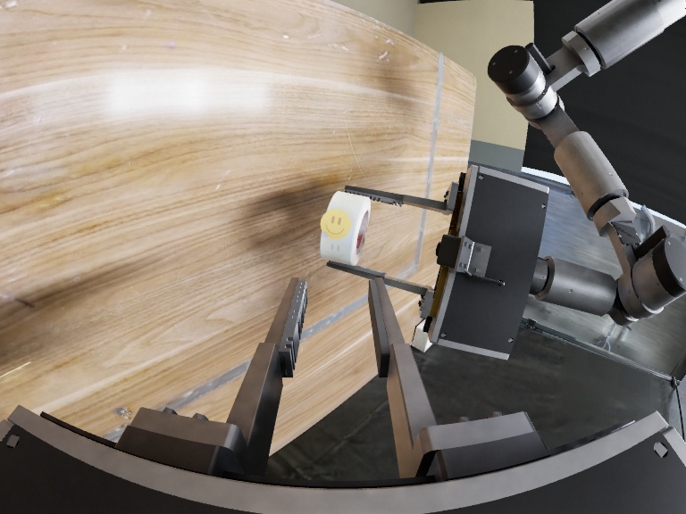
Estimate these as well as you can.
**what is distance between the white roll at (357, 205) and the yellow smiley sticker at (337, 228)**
About 2.7cm

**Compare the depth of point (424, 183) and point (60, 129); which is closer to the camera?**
Point (60, 129)

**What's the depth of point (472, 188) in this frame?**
About 24.4cm

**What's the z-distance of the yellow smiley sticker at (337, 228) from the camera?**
About 25.3cm

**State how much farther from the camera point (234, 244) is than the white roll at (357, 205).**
About 6.0cm

